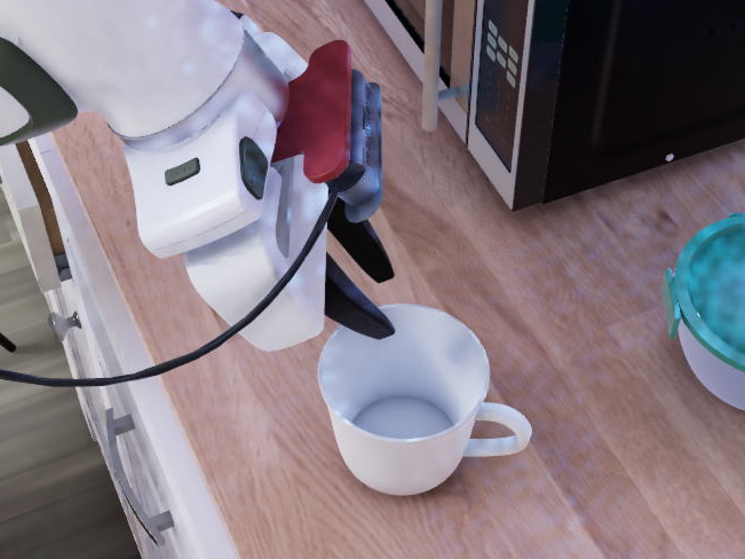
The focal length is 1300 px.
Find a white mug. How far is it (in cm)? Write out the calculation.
Location: (414, 428)
Opposite edges: (333, 428), (488, 362)
Apparent size = sqrt((488 - 333)^2 + (428 - 362)^2) = 168 px
Actual size ≈ 10.4 cm
Distance = focal length * actual size / apparent size = 1300 * 10.4 / 168 = 80.5 cm
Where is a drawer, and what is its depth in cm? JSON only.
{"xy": [132, 418], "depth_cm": 105.7}
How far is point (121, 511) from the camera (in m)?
1.865
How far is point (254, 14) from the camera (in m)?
1.168
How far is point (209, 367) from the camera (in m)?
0.900
